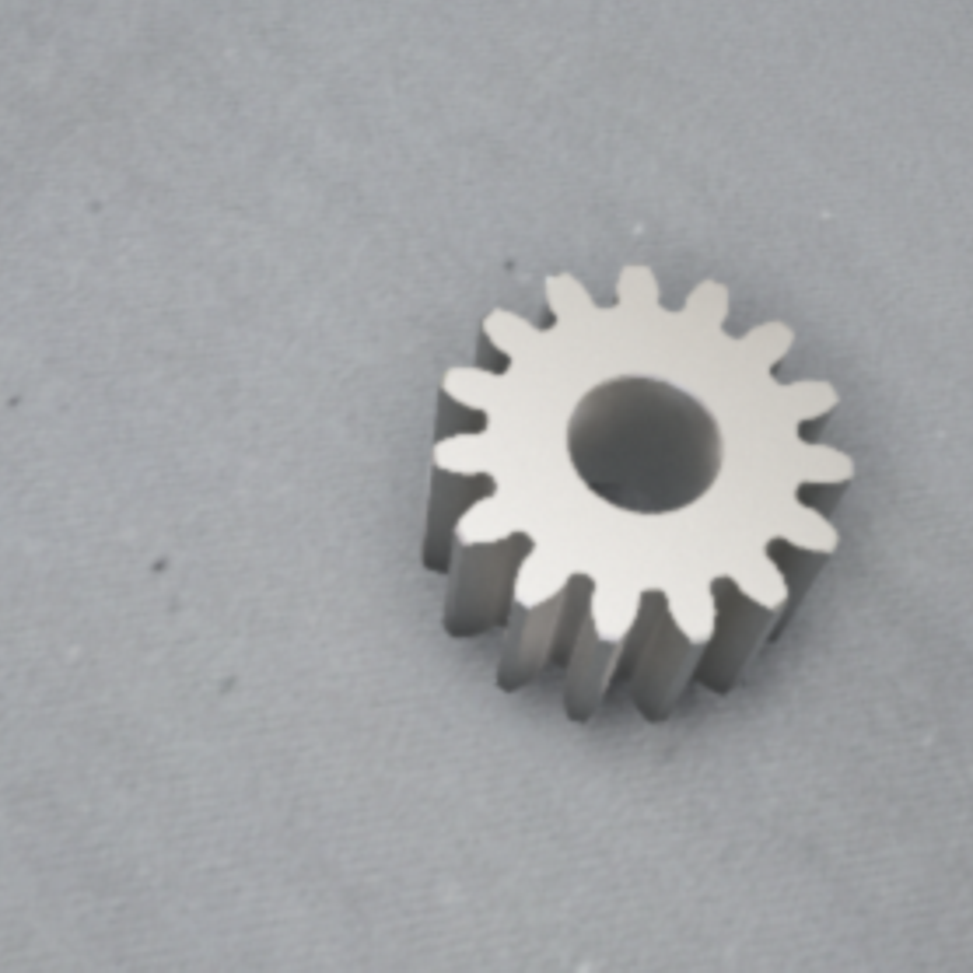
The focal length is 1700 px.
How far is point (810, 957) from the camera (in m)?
0.173
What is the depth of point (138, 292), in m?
0.197
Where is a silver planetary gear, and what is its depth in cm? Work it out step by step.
Pixel: (673, 435)
Edge pixels: (441, 376), (797, 607)
Span in the image = √((797 − 441)² + (607 − 376)²) = 424 px
True span ≈ 4.2 cm
Depth = focal length × true span ÷ span in the image = 1700 × 4.2 ÷ 424 = 16.8 cm
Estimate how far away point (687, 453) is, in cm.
18.0
